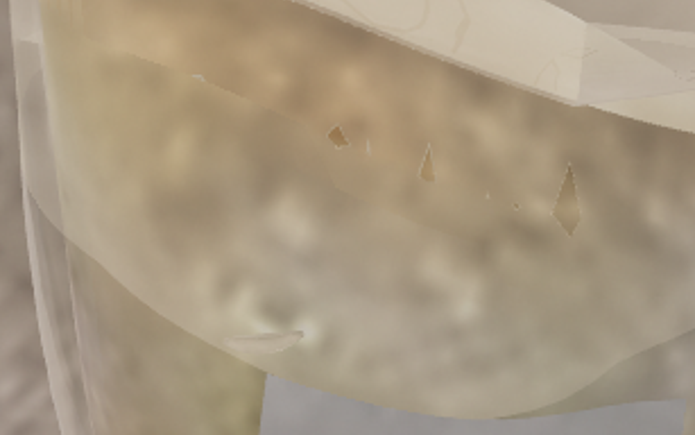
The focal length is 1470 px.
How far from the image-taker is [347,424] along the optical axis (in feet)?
0.478

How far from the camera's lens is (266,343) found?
0.473 feet

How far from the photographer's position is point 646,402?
0.488 feet

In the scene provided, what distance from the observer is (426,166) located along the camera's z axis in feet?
0.476

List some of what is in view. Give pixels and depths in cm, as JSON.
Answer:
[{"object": "packaged pastry bag", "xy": [345, 214], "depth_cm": 14.2}]

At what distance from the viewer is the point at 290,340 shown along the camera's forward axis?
0.471 feet

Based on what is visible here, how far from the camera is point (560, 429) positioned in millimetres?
146

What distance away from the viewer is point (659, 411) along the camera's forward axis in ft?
0.491
